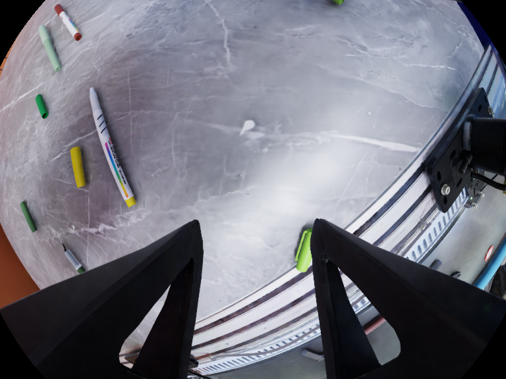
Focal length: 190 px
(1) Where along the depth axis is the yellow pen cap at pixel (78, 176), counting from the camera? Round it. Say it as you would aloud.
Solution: Fourteen centimetres
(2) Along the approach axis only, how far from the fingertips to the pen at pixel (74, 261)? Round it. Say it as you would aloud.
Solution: Five centimetres
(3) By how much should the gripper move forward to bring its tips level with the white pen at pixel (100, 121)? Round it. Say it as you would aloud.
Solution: Nine centimetres
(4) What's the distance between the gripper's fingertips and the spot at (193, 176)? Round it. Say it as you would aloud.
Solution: Ten centimetres
